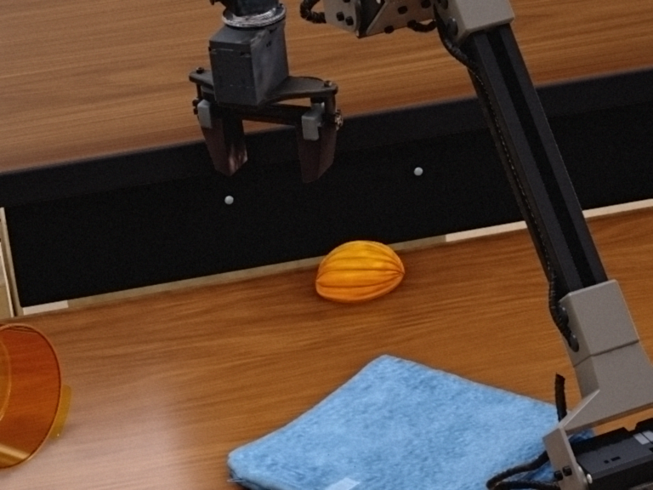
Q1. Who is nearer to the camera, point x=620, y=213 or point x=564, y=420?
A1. point x=564, y=420

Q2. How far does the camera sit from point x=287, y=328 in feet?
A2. 4.3

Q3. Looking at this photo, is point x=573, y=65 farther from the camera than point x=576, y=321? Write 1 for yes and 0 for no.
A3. 1

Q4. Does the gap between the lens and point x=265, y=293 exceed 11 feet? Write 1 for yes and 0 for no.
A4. 0

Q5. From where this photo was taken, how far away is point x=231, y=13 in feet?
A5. 4.1

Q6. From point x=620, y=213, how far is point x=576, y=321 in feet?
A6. 1.8

